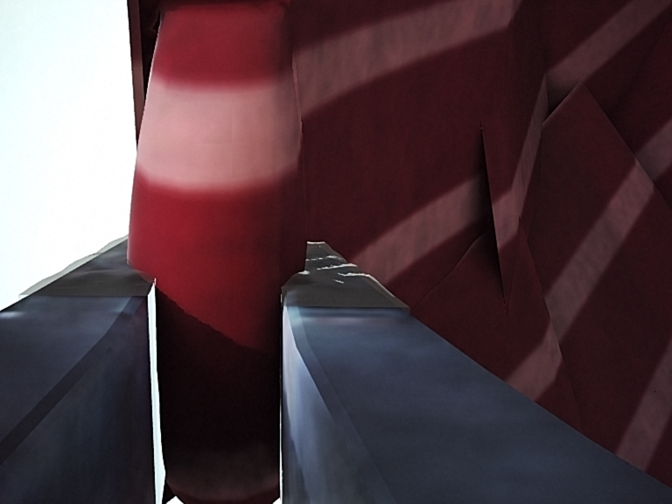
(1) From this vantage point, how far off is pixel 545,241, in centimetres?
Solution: Its depth is about 17.8 cm.
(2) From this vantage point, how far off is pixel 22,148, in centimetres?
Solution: Its depth is about 49.6 cm.
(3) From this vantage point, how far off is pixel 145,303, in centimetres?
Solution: Its depth is about 6.7 cm.
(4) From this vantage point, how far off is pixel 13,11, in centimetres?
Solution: Its depth is about 53.7 cm.
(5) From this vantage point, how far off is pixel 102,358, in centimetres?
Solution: Its depth is about 5.6 cm.
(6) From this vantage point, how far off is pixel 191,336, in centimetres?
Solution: Its depth is about 6.9 cm.
